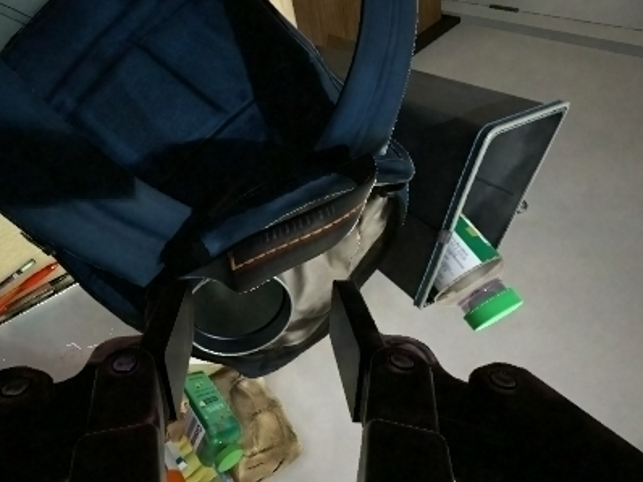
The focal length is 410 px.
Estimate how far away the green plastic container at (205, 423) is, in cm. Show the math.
Physical span ~ 10.1 cm
Endpoints: (186, 435), (229, 409)
Span in pixels = sqrt((229 - 186)**2 + (435 - 409)**2) = 50 px
Depth = focal length * physical span / span in pixels = 410 * 10.1 / 50 = 82.8 cm
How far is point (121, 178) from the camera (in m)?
0.238
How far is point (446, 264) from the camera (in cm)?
43.1
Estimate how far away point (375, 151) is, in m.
0.316
